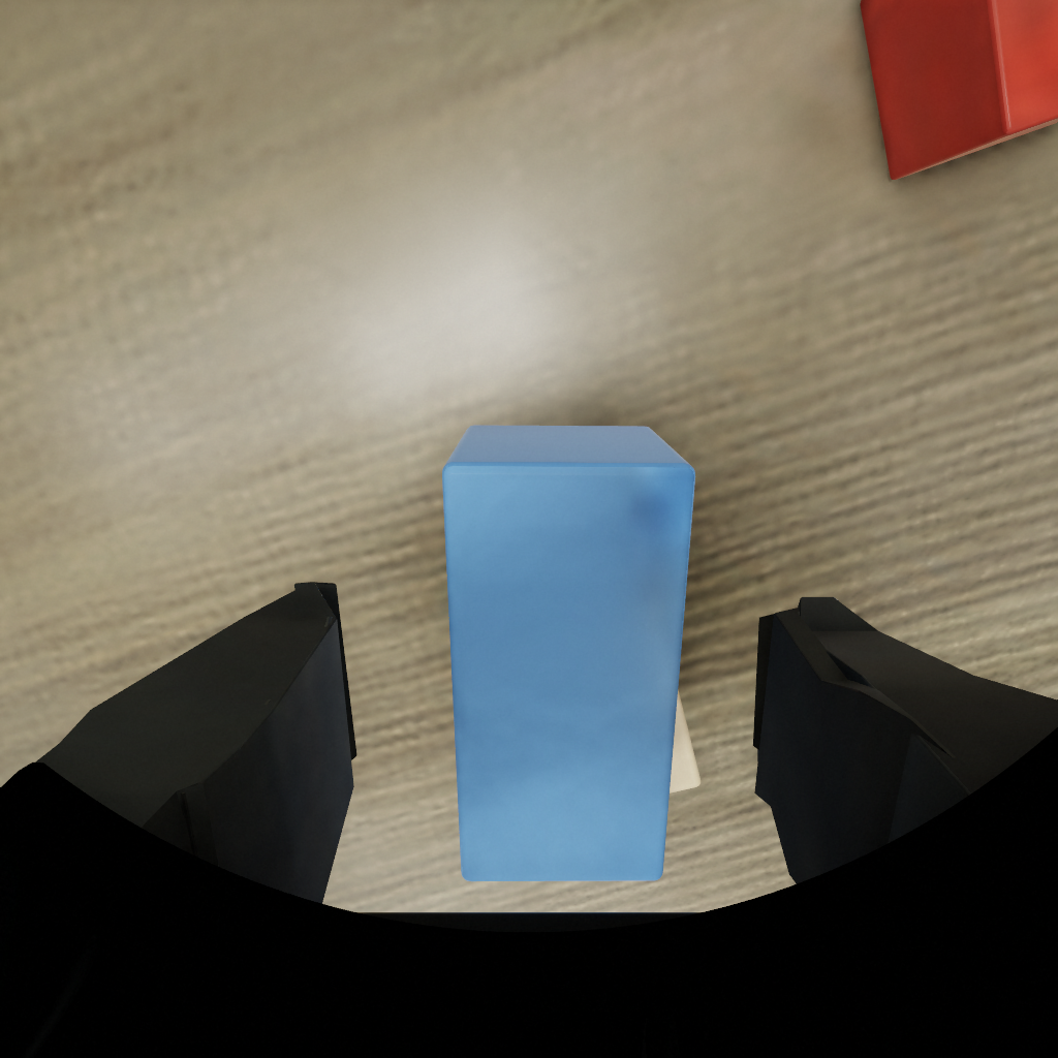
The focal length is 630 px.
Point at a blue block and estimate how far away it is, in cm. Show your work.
Location: (547, 805)
Edge pixels: (568, 425), (568, 881)
Apparent span = 881 − 425 = 456 px
True span ≈ 6.2 cm
Distance = focal length × true span / apparent span = 630 × 6.2 / 456 = 8.6 cm
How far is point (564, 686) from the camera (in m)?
0.08
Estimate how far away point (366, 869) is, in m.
0.16
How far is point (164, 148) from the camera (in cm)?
11.1
